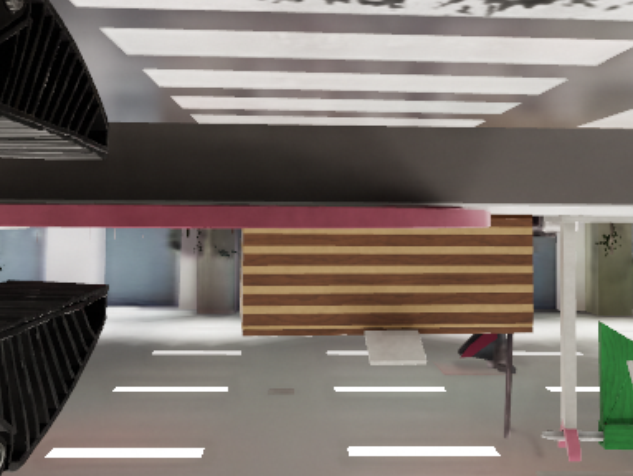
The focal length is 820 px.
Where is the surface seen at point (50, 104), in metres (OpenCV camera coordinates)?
(-0.054, -0.027, 0.166)

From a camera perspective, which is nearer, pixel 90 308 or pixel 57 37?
pixel 57 37

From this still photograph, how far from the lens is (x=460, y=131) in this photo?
250 millimetres

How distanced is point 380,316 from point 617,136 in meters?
0.31

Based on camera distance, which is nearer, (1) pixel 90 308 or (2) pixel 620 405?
(1) pixel 90 308

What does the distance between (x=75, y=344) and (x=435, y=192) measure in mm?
119

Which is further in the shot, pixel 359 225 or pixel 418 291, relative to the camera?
pixel 418 291

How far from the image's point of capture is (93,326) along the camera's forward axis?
7.50 inches

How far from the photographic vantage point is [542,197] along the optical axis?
0.25m

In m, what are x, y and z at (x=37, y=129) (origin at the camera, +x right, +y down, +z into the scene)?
(-0.054, -0.021, 0.159)

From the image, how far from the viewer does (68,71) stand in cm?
17.1

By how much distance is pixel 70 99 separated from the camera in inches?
6.77

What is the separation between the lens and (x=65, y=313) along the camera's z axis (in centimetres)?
17.2

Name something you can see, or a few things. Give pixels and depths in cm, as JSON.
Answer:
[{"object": "big platter", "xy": [65, 210], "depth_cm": 21.1}]

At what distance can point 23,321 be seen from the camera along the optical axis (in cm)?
15.6

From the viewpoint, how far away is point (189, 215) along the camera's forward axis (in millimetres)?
210

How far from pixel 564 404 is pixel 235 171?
38.9cm

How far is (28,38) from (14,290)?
0.192 ft
